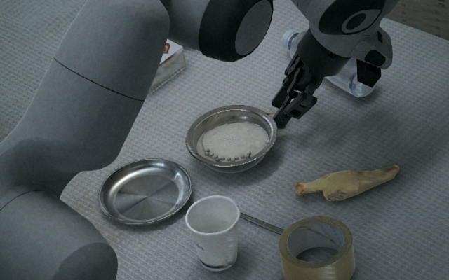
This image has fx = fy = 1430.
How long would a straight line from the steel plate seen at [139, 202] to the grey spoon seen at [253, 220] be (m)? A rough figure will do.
0.2m

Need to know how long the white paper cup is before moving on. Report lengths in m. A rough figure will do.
0.1m

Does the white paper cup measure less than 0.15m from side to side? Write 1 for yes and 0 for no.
1

